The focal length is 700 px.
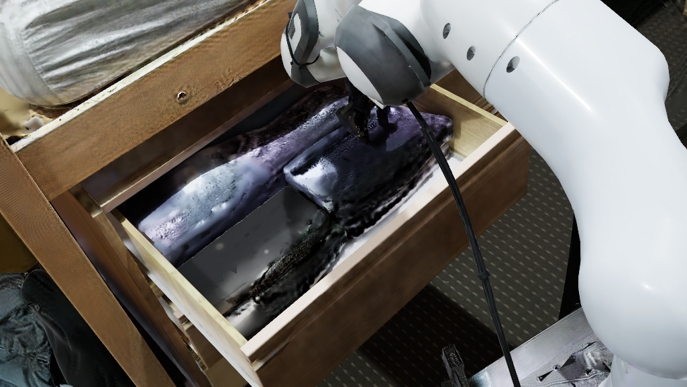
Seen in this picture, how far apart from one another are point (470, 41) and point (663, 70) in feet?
0.442

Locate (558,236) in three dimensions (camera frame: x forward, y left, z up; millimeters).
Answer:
(1898, -582, -115)

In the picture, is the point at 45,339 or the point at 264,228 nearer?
the point at 264,228

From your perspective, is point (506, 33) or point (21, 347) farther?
point (21, 347)

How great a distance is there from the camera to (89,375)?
1.619 m

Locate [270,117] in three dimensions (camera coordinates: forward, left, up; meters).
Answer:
(1.455, 0.151, 0.157)

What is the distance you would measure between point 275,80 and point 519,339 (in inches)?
35.20

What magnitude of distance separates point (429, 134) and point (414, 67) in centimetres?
14.2

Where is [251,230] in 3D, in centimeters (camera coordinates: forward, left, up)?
(123.2, 16.2, -6.4)

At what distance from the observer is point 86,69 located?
1016 millimetres

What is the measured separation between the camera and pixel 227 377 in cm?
163.8

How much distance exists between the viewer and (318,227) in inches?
48.09

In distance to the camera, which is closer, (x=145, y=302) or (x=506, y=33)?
(x=506, y=33)

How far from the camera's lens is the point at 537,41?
1.619ft

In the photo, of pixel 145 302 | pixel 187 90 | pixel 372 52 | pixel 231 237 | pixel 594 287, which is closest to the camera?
pixel 594 287

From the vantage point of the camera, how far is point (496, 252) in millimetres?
1894

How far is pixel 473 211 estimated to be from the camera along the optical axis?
1.203 metres

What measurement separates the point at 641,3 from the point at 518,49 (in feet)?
7.521

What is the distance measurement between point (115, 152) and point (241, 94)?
279mm

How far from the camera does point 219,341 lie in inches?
45.30

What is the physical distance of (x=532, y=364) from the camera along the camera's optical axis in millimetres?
871

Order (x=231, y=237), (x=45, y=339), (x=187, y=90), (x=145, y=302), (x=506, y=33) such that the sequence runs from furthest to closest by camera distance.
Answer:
(x=45, y=339) → (x=145, y=302) → (x=231, y=237) → (x=187, y=90) → (x=506, y=33)

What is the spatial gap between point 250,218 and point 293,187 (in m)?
0.134
